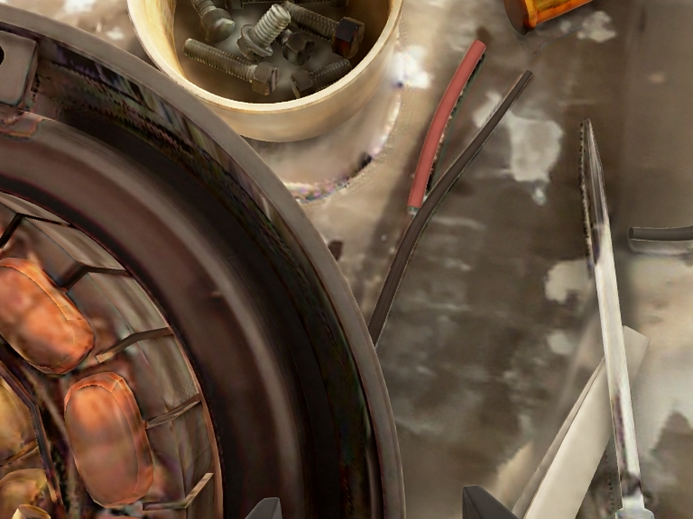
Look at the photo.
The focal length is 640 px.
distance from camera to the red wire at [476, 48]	0.16 metres.
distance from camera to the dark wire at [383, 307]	0.16 metres.
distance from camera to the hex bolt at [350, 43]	0.15 metres.
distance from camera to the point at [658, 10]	0.17 metres.
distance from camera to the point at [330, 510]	0.13 metres.
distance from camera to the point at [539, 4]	0.16 metres.
